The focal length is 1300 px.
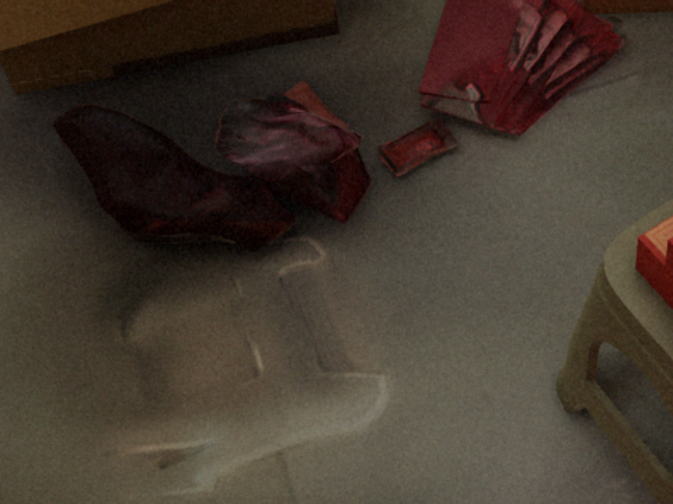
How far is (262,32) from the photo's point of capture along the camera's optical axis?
6.096ft

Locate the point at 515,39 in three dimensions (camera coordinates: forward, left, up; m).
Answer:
(1.766, -0.243, 0.289)

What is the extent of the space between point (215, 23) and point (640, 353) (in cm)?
84.5

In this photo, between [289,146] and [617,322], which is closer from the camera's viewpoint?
[617,322]

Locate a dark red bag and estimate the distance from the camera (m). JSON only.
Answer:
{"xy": [166, 205], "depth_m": 1.652}

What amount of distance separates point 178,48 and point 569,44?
55.4cm

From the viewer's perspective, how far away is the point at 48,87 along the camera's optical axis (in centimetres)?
190.1

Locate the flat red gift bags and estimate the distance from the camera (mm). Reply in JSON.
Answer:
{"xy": [457, 59], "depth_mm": 1764}

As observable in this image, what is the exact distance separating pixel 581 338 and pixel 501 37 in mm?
545

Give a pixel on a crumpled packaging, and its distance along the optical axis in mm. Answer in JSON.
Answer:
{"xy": [285, 133], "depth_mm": 1627}

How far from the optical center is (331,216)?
5.577ft

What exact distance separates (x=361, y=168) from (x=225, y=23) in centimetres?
31.4

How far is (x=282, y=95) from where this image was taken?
1685mm

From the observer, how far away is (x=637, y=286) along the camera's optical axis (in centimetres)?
125.7

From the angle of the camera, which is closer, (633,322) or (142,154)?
(633,322)

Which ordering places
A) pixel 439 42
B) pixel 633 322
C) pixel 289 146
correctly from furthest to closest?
pixel 439 42 > pixel 289 146 > pixel 633 322

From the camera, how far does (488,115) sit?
1722 mm

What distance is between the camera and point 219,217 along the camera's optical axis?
5.394ft

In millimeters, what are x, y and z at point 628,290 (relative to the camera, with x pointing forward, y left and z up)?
(1256, -282, -37)

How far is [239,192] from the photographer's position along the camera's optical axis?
165.4cm

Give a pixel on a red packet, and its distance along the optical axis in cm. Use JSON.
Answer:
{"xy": [426, 147], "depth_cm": 172.5}
